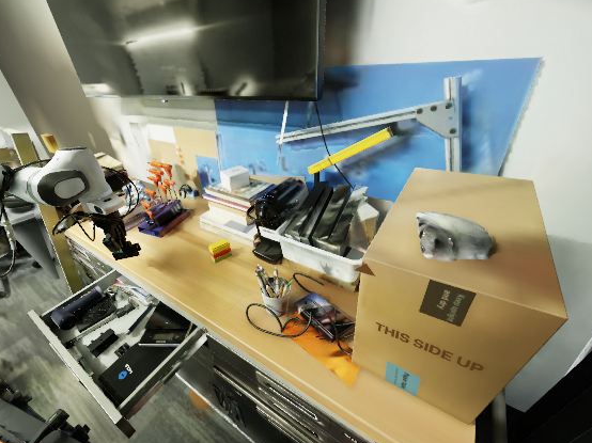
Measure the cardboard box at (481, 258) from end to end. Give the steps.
Physical span ≈ 50.4 cm
Edges: (404, 390), (528, 180)
Span in pixels = sqrt((528 - 404)^2 + (390 - 180)^2) = 244 px
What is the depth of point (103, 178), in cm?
73.2
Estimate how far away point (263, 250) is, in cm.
88.0
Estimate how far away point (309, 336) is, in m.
0.631
